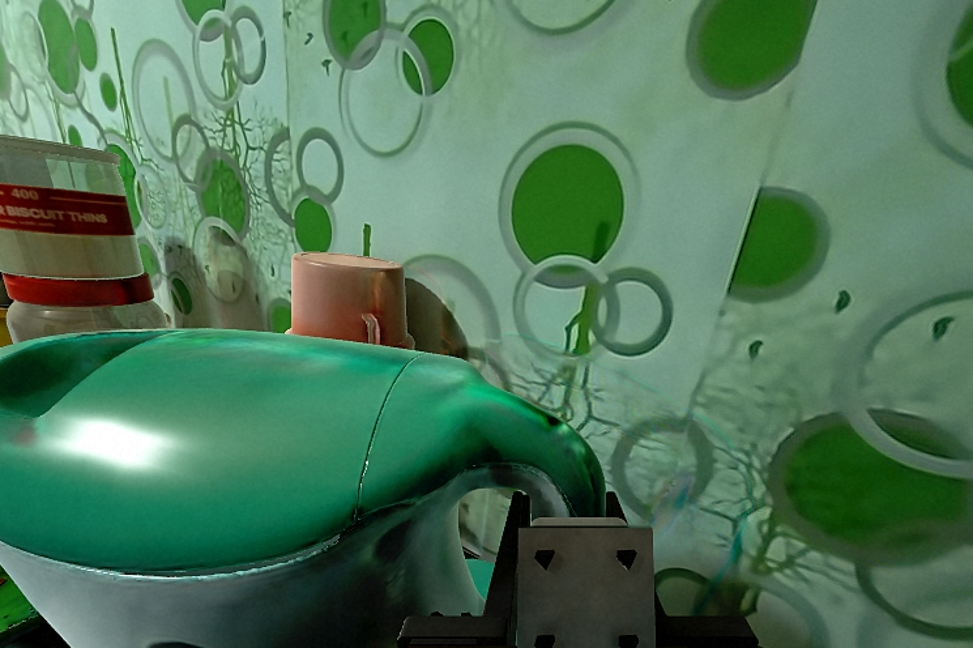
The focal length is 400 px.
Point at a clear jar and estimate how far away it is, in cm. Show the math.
Position in the image: (50, 225)
Endpoints: (39, 278), (53, 154)
Size in pixels = √((53 - 39)² + (278 - 154)²) = 125 px
Real size ≈ 11.1 cm
Distance from the camera = focal length × real size / size in pixels = 400 × 11.1 / 125 = 35.5 cm
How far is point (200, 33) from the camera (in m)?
0.435
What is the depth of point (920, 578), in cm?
25.8
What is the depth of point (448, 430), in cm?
11.2
